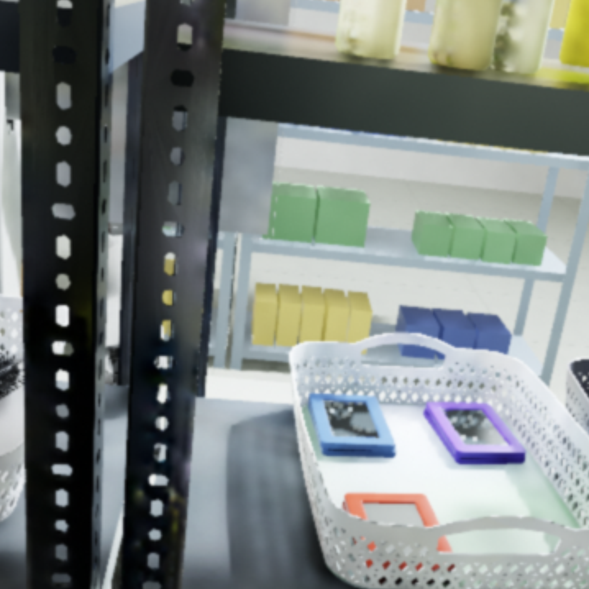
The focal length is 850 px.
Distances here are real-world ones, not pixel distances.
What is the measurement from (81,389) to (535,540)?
0.431m

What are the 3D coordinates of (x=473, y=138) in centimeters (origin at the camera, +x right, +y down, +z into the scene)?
(9.2, -8.0, 43.7)

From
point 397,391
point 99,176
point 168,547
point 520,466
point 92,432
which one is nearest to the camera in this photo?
point 99,176

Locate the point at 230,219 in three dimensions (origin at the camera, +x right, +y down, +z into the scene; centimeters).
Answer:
(-6.3, -7.4, 84.4)

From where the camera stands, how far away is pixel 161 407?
47.7 cm

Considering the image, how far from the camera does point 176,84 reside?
421 mm

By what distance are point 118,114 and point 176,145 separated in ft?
1.309

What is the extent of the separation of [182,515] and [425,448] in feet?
1.280

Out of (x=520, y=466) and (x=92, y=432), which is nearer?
(x=92, y=432)

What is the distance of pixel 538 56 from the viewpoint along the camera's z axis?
0.499 metres

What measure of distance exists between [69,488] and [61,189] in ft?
0.575

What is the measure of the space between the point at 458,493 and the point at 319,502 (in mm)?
174

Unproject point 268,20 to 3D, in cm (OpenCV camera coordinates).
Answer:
(-2.4, -25.0, 78.4)

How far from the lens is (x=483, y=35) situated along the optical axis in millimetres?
472

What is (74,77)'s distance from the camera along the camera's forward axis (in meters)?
0.412

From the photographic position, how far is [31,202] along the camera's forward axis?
1.415ft

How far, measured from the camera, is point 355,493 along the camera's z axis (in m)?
0.721

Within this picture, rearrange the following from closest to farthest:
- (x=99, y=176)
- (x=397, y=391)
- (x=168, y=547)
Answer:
1. (x=99, y=176)
2. (x=168, y=547)
3. (x=397, y=391)

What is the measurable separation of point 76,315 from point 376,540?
0.280m

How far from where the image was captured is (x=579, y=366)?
0.931 meters

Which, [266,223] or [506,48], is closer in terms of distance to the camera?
[506,48]

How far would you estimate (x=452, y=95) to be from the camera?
16.88 inches

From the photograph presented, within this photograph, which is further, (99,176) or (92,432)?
(92,432)
